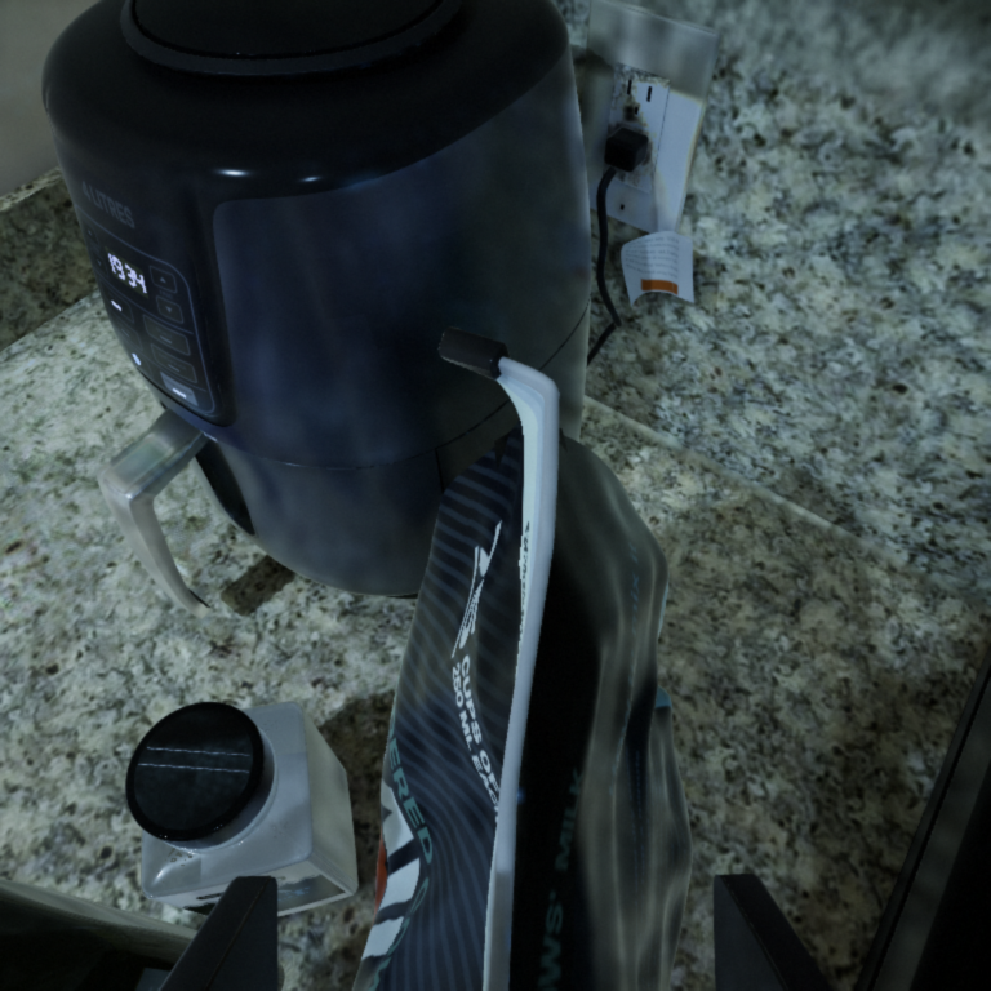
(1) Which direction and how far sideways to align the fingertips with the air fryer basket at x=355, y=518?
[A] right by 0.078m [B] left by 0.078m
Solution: B
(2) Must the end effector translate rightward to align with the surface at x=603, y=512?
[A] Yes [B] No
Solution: A
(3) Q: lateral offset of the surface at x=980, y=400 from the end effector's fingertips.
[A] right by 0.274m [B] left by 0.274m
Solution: A
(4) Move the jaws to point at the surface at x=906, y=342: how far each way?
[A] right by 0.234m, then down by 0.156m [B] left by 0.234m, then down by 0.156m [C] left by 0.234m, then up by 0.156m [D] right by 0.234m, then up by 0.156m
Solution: D
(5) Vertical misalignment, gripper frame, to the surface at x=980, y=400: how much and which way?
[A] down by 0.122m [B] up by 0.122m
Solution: B
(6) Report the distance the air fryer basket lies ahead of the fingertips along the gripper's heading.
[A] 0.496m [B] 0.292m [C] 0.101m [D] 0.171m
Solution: B
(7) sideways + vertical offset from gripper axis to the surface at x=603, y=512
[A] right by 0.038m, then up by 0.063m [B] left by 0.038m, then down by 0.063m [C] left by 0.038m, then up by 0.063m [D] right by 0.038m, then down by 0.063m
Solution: A
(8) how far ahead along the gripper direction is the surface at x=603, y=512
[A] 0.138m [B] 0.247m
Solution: A
